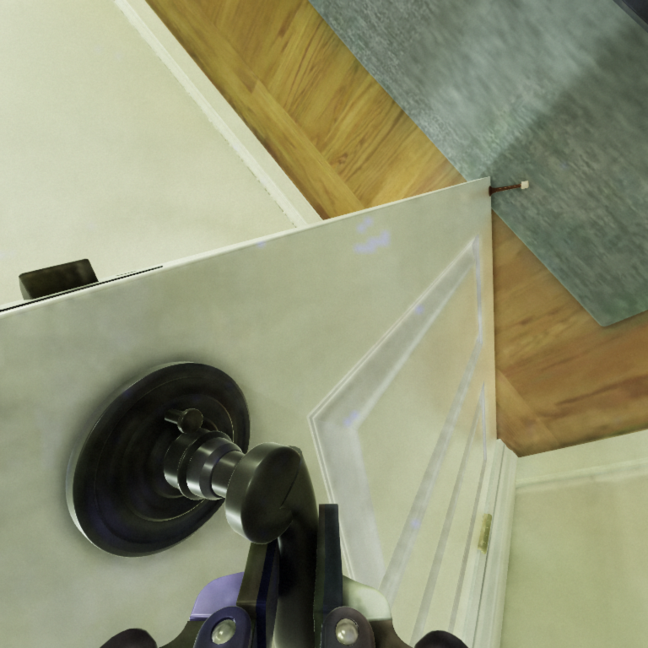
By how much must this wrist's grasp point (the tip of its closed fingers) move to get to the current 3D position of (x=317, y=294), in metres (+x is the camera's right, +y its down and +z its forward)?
(0.005, -0.092, 0.075)

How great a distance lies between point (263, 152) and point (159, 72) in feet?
1.211

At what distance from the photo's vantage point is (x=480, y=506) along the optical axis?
773mm

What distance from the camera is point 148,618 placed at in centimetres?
11.2

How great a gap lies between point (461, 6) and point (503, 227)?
0.486 meters

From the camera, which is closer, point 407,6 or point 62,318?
point 62,318

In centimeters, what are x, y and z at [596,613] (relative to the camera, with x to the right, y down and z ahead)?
(50.0, 53.1, 58.2)

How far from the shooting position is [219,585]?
0.086 m

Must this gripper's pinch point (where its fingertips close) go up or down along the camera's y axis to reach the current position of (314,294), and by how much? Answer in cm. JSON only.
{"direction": "up", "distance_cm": 9.2}

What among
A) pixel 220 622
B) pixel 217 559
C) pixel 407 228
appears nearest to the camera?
pixel 220 622

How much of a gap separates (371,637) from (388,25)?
3.502 ft

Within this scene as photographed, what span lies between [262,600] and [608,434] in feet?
3.762

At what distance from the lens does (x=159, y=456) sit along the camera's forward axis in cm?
10.3

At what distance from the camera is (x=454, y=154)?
0.802 metres

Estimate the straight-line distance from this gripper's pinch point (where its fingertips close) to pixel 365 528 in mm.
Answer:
181

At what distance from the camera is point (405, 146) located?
860 mm

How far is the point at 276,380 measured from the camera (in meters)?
0.162

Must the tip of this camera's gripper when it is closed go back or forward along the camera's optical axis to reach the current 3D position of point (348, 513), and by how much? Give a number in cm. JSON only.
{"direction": "forward", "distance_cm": 13.1}

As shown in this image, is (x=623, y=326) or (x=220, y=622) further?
(x=623, y=326)

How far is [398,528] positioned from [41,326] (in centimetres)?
33.9

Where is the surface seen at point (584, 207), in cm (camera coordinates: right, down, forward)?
(58.2, -26.1, 71.0)

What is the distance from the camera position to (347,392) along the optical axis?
9.52 inches

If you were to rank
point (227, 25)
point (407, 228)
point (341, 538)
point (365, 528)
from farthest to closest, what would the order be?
point (227, 25)
point (407, 228)
point (365, 528)
point (341, 538)

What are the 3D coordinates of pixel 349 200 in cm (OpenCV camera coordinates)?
(8.1, -39.1, 100.5)

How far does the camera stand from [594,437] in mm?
894

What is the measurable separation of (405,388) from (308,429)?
0.528 feet

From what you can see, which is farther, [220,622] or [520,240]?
[520,240]
